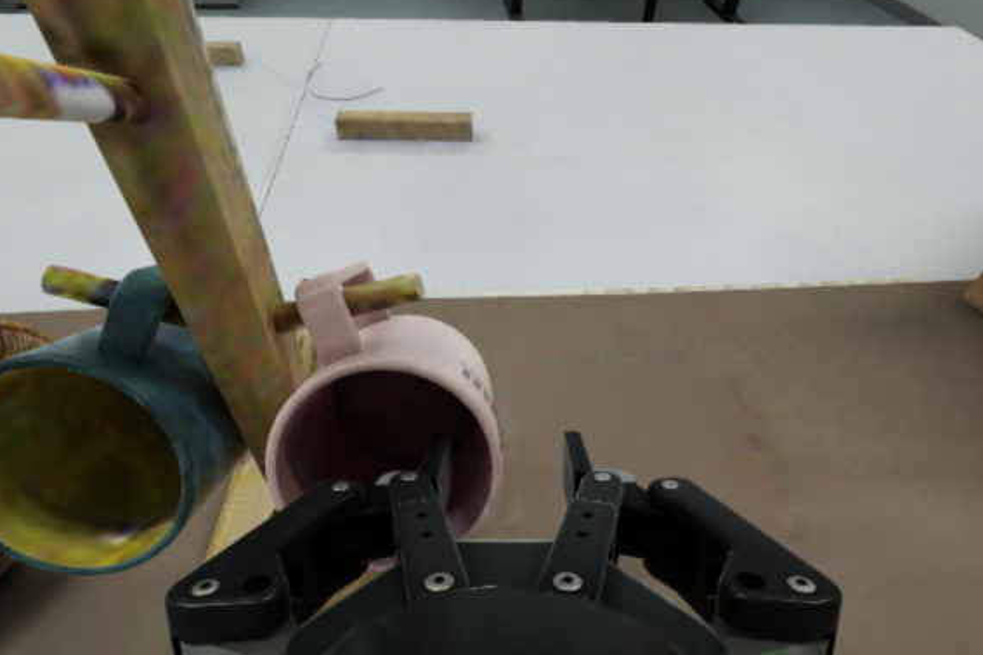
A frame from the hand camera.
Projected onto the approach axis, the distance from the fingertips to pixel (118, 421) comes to 5.6cm.
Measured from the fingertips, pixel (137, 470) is 17.3cm away.
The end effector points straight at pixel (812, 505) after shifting 21.9cm to the right and 11.6cm down.
